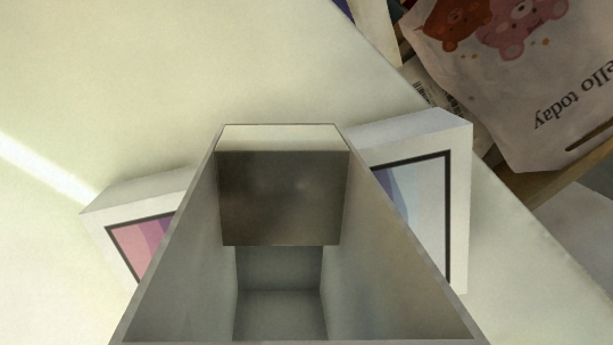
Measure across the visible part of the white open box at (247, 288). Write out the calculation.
True size ≈ 3.6 cm
Opposite edges: (136, 288), (452, 288)
Size in the image = 452 - 136 = 316 px
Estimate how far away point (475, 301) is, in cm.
20.7
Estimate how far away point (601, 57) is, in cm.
24.5
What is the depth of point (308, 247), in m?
0.12
